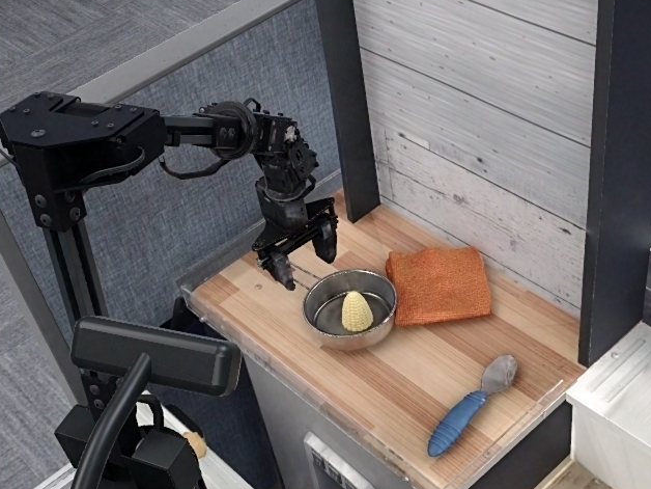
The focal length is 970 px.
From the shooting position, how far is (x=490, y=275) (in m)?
1.02

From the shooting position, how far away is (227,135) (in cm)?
78.8

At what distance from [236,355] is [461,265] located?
558 millimetres

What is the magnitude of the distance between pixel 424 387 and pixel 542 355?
119mm

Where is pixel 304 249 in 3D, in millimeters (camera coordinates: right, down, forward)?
(-24, 6, 1090)

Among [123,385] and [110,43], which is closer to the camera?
[123,385]

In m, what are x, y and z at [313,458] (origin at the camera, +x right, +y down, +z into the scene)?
(-0.013, 0.231, 1.042)

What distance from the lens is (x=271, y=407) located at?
3.647 ft

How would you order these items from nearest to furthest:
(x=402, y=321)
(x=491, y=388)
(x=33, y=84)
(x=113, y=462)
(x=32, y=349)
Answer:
(x=113, y=462), (x=491, y=388), (x=402, y=321), (x=32, y=349), (x=33, y=84)

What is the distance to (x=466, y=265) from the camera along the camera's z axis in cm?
101.7

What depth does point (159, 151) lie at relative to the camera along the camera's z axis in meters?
0.64

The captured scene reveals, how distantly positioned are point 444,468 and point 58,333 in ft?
1.41

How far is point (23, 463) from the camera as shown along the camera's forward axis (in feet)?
5.56

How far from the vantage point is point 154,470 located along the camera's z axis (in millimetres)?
728

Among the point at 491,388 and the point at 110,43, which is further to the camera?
the point at 110,43

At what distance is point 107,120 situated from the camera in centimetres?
62.4

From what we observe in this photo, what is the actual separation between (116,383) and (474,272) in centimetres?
43.3
